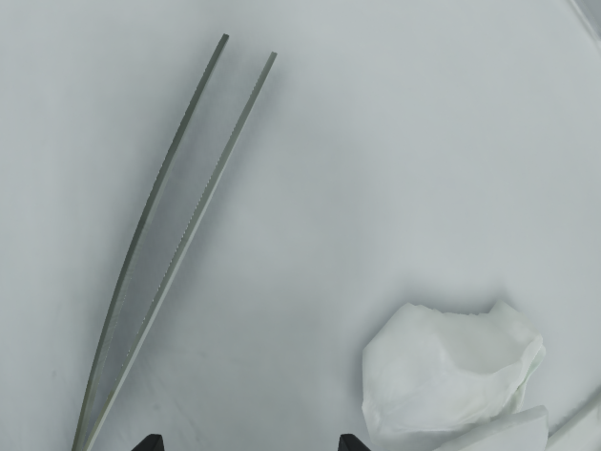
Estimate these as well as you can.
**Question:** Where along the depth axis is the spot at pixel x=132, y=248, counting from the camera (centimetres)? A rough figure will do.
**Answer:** approx. 14 centimetres

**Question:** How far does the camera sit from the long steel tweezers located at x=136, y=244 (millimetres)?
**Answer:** approx. 140 millimetres

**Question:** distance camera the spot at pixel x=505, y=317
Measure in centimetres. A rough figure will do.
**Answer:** approx. 16 centimetres

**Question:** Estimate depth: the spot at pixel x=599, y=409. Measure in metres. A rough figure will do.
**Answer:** approx. 0.17 metres

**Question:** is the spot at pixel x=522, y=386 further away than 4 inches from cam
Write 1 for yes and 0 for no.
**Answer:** 1

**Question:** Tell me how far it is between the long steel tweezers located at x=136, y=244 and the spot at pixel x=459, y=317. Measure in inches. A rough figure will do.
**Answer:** approx. 5 inches

